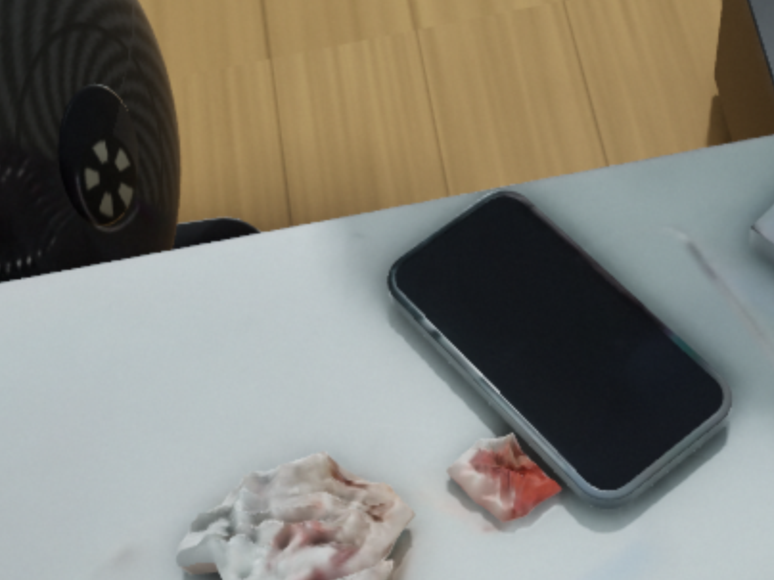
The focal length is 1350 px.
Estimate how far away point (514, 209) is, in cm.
60.9
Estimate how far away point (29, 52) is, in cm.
108.0
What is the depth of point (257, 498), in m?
0.54
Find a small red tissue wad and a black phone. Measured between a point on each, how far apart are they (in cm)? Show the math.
Small red tissue wad: at (497, 460), depth ≈ 55.3 cm
Black phone: at (552, 318), depth ≈ 58.0 cm
Offset across the image ≈ 6.5 cm
Depth offset = 58.0 - 55.3 = 2.7 cm
Straight-line distance = √(offset across the image² + depth offset²) = √(6.5² + 2.7²) = 7.0 cm
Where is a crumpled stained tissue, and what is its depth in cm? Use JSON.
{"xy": [315, 573], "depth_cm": 52.9}
